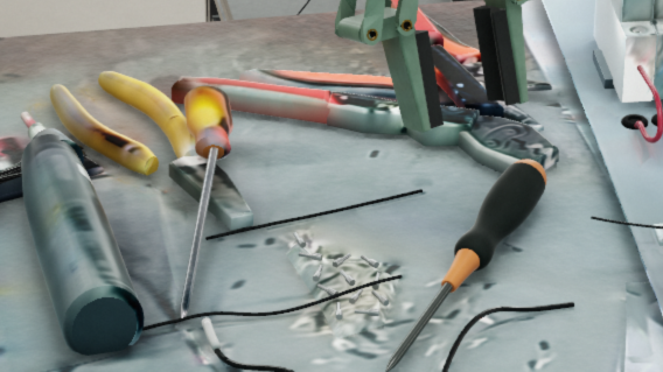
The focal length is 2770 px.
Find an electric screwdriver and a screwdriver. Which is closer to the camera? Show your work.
Electric screwdriver: at (90, 258), depth: about 133.0 cm
Screwdriver: at (200, 99), depth: about 147.2 cm
Comparison: 133.0 < 147.2
Answer: electric screwdriver
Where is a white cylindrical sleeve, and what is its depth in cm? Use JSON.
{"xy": [207, 322], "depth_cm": 133.8}
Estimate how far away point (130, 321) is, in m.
1.316
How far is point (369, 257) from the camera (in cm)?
140.3
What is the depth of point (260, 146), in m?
1.497
